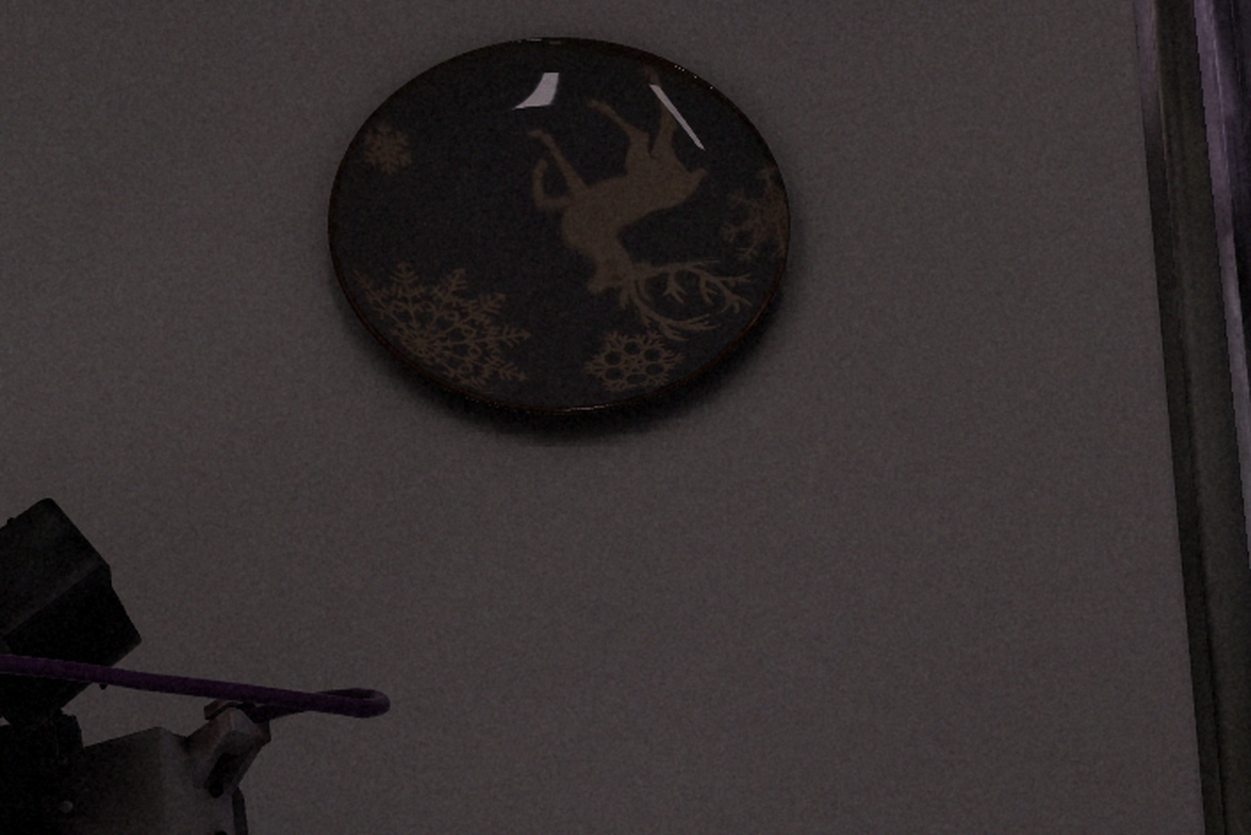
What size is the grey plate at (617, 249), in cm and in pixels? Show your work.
True size ≈ 21.6 cm
Opposite edges: (328, 226), (789, 226)
Apparent size = 789 - 328 = 461 px
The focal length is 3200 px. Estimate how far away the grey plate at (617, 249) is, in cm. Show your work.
Depth = focal length × true size / apparent size = 3200 × 21.6 / 461 = 149.9 cm
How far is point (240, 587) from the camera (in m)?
1.403
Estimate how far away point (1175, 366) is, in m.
1.504
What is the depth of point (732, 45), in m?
1.582
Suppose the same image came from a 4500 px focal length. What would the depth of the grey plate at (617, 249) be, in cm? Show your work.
Depth = focal length × true size / apparent size = 4500 × 21.6 / 461 = 210.8 cm
